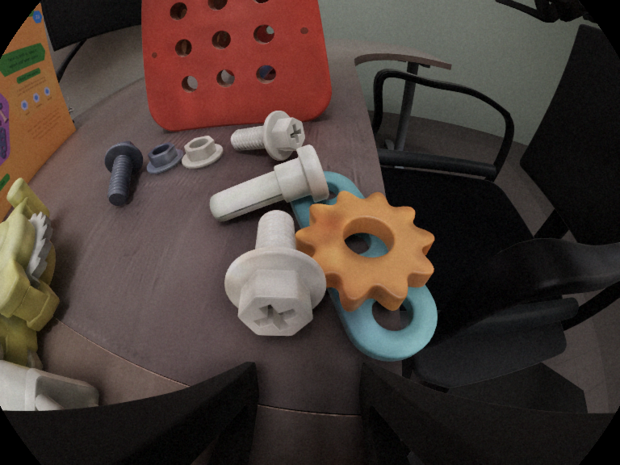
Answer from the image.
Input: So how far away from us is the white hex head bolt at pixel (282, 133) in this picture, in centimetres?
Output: The camera is 13.5 centimetres from the white hex head bolt at pixel (282, 133).
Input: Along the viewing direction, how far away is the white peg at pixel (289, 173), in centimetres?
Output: 10.5 centimetres from the camera.
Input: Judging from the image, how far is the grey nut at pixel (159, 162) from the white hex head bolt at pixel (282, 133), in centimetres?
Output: They're about 9.8 centimetres apart.
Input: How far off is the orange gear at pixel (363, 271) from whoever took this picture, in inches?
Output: The depth is 3.1 inches.
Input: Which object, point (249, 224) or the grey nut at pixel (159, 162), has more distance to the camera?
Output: The grey nut at pixel (159, 162) is the farther one.
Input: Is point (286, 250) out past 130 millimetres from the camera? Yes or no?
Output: no
